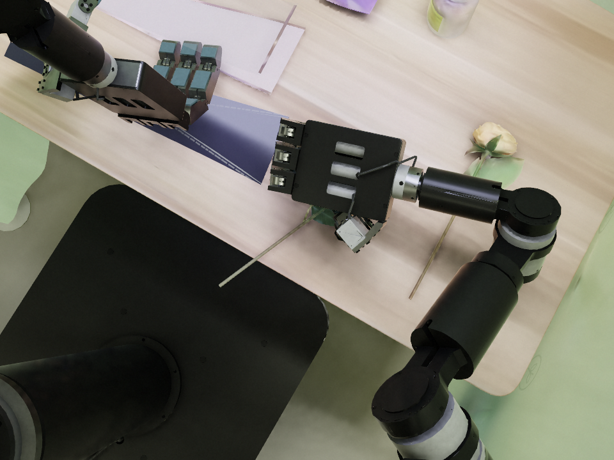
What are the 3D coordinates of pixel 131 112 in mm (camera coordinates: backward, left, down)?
(-819, 228, -153)

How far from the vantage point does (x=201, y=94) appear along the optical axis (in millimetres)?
882

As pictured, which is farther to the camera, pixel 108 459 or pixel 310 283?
pixel 108 459

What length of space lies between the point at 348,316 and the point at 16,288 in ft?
2.897

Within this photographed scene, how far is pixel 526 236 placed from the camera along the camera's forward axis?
0.700m

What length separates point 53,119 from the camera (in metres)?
0.953

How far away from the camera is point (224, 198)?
92.4 centimetres

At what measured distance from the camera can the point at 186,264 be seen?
1.265 m

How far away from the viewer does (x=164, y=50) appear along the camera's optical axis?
913mm

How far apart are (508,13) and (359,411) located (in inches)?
41.47

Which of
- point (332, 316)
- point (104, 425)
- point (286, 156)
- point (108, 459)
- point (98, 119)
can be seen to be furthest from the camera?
point (332, 316)

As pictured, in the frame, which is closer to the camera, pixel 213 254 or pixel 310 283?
pixel 310 283

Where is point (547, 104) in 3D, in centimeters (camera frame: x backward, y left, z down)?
(-91.5, -36.2, -18.9)

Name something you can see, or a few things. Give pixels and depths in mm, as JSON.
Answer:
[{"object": "yellow rose", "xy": [324, 213], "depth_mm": 909}]

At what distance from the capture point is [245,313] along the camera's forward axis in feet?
4.090

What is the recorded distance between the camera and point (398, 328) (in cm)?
88.6

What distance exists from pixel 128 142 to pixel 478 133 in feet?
1.695

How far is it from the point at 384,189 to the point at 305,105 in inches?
10.27
